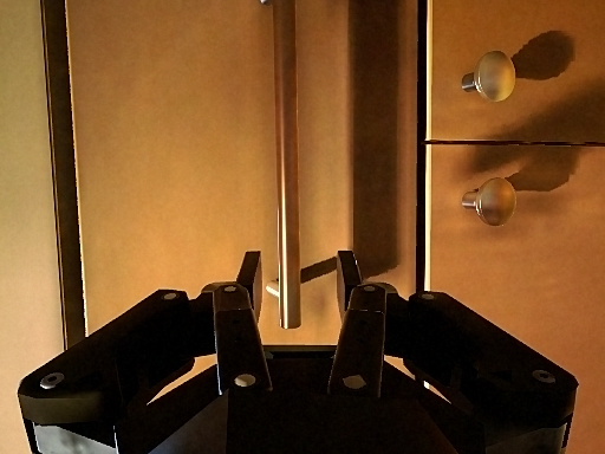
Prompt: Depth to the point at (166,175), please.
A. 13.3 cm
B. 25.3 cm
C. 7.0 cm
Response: B.

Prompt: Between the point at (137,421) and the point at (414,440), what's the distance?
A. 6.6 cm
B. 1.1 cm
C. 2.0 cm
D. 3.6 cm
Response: A.

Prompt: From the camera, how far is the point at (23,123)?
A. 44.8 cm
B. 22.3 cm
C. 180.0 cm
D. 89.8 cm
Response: B.

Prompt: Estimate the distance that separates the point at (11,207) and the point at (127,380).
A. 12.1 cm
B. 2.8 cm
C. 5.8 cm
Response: A.

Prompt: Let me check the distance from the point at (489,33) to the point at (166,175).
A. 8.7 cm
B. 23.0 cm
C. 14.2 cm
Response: B.

